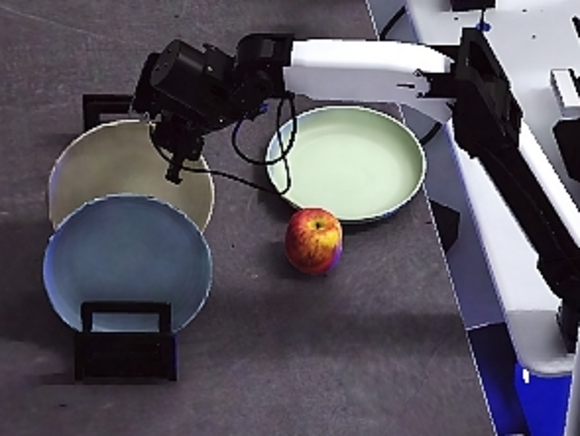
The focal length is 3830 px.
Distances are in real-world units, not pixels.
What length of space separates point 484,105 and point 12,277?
67.2 centimetres

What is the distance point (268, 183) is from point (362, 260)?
168 mm

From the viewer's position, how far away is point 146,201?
4.43 m

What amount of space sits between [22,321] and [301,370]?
335 millimetres

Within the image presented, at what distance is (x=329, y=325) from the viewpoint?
4.53 m

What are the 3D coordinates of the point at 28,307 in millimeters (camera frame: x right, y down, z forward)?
(-309, 106, 4535)

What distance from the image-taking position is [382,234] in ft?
15.22

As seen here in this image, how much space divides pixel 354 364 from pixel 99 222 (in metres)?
0.34

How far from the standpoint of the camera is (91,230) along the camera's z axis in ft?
14.59

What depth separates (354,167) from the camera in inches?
185.42

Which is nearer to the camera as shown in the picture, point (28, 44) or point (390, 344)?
point (390, 344)

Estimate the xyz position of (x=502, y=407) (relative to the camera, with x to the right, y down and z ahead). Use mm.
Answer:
(291, 260, 5254)

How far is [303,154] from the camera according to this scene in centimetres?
472.2

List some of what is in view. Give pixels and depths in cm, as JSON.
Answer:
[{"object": "black plate rack", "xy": [144, 360], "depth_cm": 443.6}, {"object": "red apple", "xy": [311, 228], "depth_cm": 455.7}]

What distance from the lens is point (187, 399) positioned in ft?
14.59

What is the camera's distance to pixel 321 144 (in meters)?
4.74

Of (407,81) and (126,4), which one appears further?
(126,4)

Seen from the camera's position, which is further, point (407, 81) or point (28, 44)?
point (28, 44)
